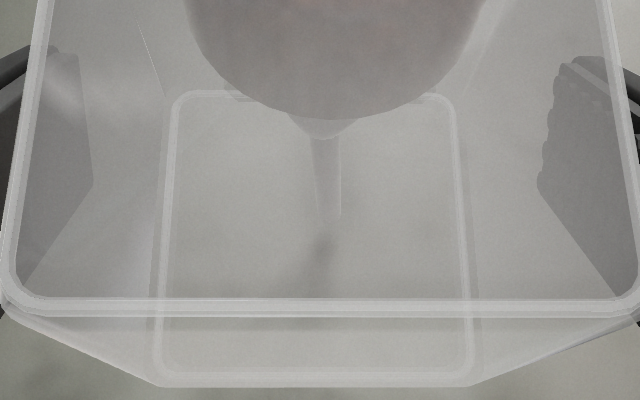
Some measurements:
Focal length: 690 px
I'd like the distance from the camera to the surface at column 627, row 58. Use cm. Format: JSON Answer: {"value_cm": 15.8}
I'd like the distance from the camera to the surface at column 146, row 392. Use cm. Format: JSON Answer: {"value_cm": 13.0}
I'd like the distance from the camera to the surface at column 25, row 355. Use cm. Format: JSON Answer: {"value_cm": 13.2}
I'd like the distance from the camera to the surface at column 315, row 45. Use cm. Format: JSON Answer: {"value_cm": 5.2}
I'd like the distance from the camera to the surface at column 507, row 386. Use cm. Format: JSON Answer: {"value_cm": 13.2}
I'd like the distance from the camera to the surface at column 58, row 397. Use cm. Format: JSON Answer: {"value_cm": 12.9}
